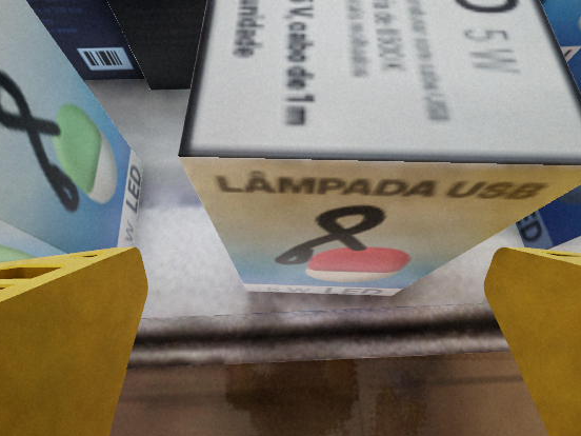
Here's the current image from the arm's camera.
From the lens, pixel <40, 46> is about 8.8 cm away.
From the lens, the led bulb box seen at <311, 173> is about 4.8 cm away.
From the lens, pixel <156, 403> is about 19.5 cm away.
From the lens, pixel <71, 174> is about 9.7 cm away.
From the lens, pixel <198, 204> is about 14.6 cm away.
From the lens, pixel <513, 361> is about 21.3 cm away.
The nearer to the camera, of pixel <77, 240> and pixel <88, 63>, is pixel <77, 240>.
